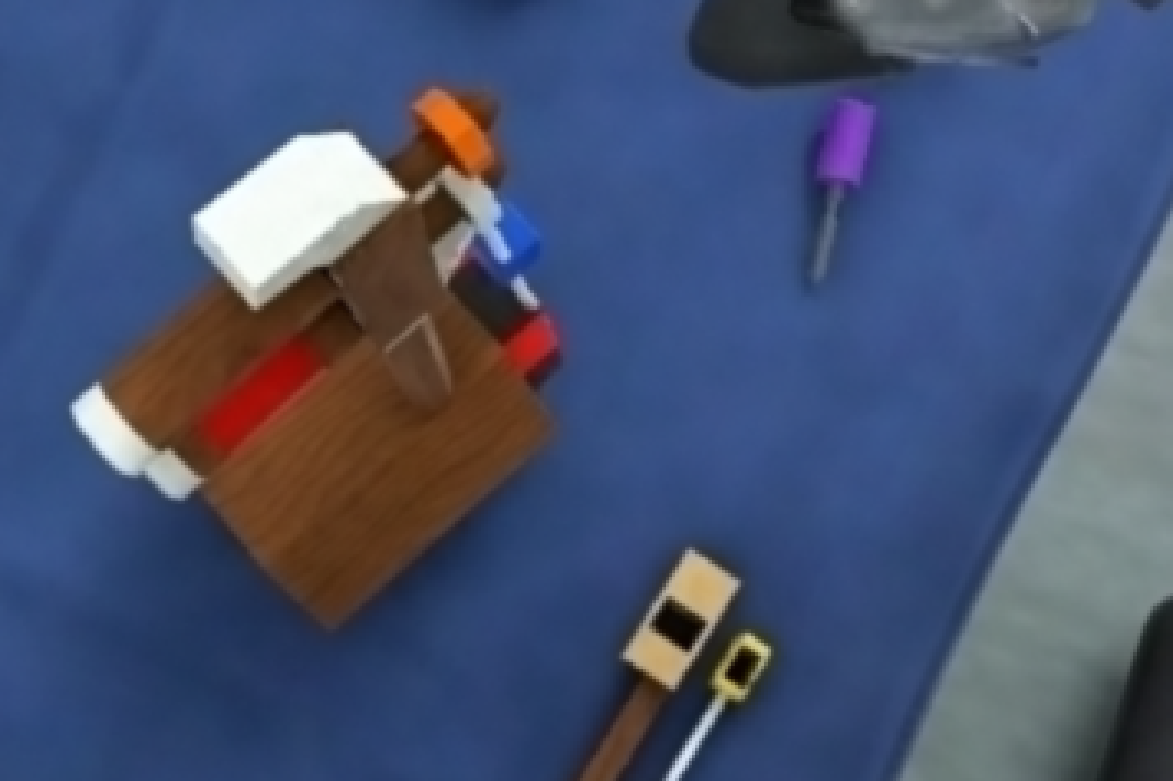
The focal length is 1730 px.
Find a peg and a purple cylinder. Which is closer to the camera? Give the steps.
Peg: at (169, 367), depth ~ 30.3 cm
Purple cylinder: at (851, 126), depth ~ 54.7 cm
Comparison: 30.3 < 54.7
Answer: peg
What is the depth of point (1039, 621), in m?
1.194
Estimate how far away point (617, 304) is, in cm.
55.8
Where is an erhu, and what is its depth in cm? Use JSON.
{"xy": [423, 453], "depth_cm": 47.4}
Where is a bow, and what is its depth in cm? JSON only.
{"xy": [693, 571], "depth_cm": 51.9}
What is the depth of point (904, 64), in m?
0.243
